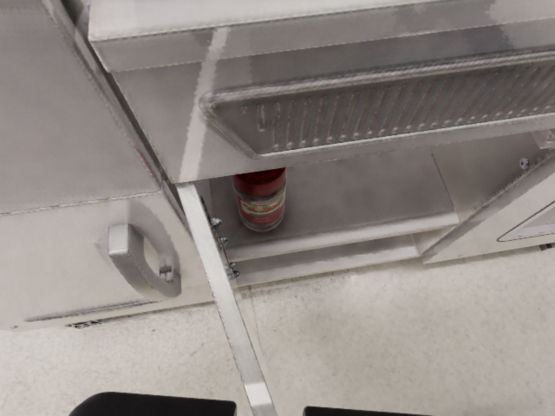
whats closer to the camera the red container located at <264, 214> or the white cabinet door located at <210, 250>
The white cabinet door is the nearer one.
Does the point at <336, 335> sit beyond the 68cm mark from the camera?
No
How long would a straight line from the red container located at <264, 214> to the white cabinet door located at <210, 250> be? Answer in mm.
Estimated: 136mm.
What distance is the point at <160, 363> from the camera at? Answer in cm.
48.2cm, roughly.
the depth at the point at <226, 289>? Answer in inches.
5.9in or so.
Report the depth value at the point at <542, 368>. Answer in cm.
48.6cm.
